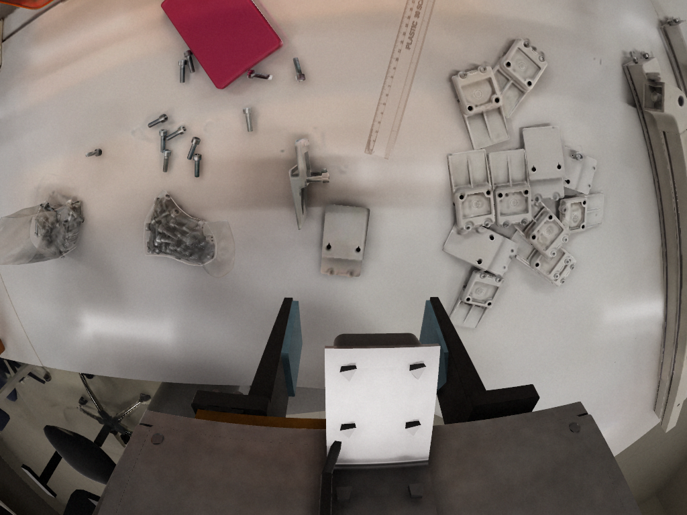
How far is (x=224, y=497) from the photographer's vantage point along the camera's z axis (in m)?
0.067

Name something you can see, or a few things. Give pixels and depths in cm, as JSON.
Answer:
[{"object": "grooved rail", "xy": [636, 72], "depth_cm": 25.9}, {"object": "bracket", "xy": [344, 240], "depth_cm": 36.0}, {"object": "clear ruler", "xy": [420, 11], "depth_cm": 27.4}, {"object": "chair", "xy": [100, 465], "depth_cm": 109.5}, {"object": "pink box", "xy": [237, 34], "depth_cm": 27.5}]

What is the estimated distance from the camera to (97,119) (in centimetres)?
31.1

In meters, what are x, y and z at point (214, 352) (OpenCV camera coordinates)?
(-0.185, 0.136, 0.441)

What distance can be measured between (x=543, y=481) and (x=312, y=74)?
0.356 m

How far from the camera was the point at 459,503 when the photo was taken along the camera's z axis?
6.6 centimetres

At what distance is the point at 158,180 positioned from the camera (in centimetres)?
34.5

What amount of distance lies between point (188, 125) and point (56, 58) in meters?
0.250

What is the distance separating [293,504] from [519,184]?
1.229 feet

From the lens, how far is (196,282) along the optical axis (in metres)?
0.397

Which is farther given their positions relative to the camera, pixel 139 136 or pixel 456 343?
pixel 139 136

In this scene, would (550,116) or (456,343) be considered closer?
(456,343)

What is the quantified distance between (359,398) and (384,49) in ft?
1.089

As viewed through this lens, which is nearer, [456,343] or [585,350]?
[456,343]

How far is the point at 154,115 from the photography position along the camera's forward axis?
1.035 ft

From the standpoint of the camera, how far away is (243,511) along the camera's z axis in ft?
0.211

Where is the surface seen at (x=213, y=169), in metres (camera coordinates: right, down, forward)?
(-0.144, -0.098, 0.343)

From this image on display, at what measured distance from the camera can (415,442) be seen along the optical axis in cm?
7.6
